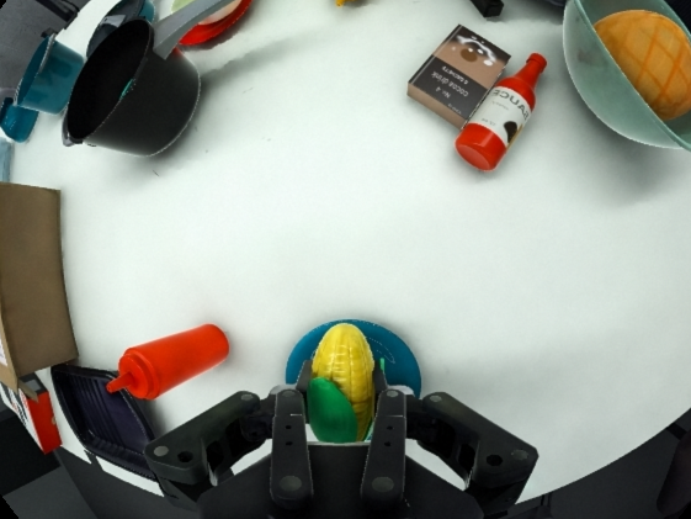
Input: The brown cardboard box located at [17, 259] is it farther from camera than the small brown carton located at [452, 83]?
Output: yes
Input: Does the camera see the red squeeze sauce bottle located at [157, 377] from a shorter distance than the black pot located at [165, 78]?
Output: yes
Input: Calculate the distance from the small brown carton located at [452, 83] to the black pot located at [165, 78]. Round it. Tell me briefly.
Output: That's roughly 8 inches.
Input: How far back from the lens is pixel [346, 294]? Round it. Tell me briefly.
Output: That's 8 inches.
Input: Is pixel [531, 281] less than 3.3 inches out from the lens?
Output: no
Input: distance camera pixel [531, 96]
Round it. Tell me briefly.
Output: It's roughly 6 inches from the lens.
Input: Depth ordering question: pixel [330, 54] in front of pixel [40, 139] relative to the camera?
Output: yes
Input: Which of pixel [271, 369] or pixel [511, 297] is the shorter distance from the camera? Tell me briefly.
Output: Pixel [511, 297] is closest.
